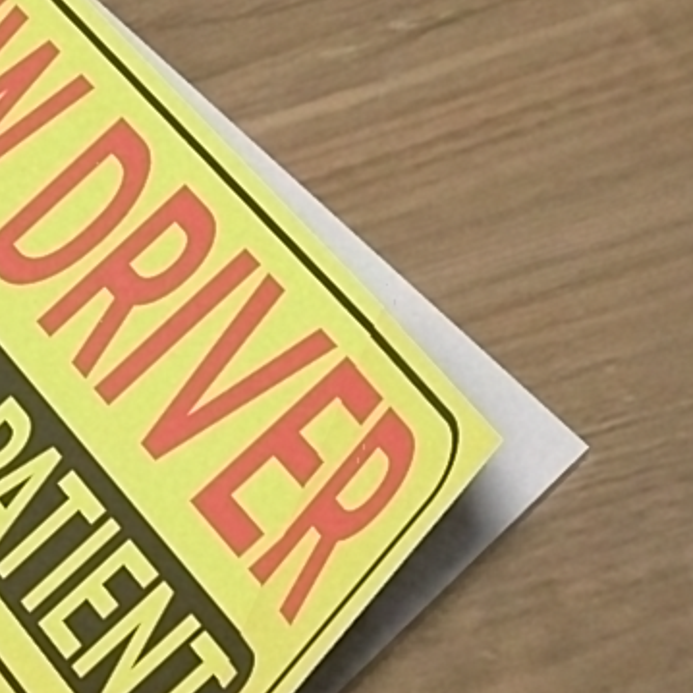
Would you say the bumper sticker at (12,168) lies more than 2 m from where the camera is?
=> Nope
If I'm looking through this camera, how far away is point (132,315), in m? No need to be exact.
=> 0.92
Could you estimate how far point (230,151) is from the camera, in m? No need to be exact.
=> 0.93
Next, the distance between the bumper sticker at (12,168) and point (43,6). Report lengths in m. No need to be exact.
=> 0.04
How far into the scene is point (587,348), counting from the camera, in m? No need to be exact.
=> 0.86
I want to know how far point (680,470) is from the camera. Report lengths in m. No need to be exact.
=> 0.83
Checking: how far is point (43,6) from my camera right now, in m? No need to be exact.
=> 0.98
In this photo, does point (527,184) lie less than 0.4 m from the point the shot was taken from?
=> Nope
